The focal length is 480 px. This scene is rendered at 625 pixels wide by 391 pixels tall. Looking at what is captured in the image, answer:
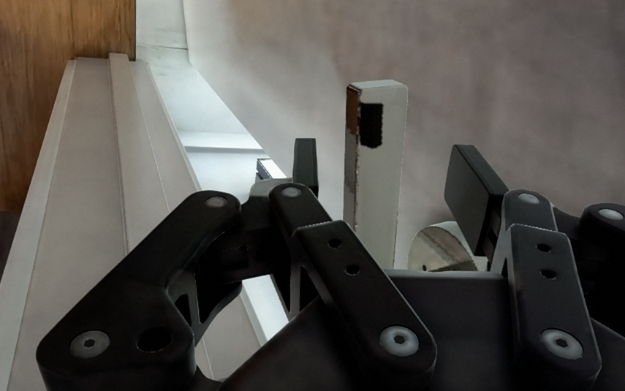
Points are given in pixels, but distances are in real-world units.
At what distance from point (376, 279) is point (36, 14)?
1053 millimetres

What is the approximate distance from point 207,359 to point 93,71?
77.1 centimetres

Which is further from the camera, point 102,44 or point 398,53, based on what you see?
point 102,44

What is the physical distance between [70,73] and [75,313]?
0.909 meters

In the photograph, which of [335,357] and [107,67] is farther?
[107,67]

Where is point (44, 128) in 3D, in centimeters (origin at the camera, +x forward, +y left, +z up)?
(100.9, 55.8, 13.9)

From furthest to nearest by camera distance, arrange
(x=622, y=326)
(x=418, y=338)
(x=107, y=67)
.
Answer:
(x=107, y=67) → (x=622, y=326) → (x=418, y=338)

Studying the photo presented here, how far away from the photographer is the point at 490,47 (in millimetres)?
202

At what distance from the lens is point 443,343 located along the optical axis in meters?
0.084

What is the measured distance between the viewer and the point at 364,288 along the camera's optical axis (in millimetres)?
85

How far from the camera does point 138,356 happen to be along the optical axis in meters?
0.075

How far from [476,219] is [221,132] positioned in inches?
41.67

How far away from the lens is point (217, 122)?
44.89 inches

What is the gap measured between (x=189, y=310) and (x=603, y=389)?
0.256ft

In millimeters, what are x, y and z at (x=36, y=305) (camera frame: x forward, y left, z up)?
(289, 164, -65)

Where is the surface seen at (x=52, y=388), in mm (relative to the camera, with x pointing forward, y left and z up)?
(75, 40, -30)

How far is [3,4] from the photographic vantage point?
2.935ft

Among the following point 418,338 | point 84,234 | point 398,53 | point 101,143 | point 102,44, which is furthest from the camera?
point 102,44

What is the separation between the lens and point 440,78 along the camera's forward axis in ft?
0.778

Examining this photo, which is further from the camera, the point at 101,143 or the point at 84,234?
the point at 101,143

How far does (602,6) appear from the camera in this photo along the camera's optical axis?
15.3 cm

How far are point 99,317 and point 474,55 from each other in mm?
188

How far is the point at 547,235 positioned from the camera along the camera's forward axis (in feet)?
0.335
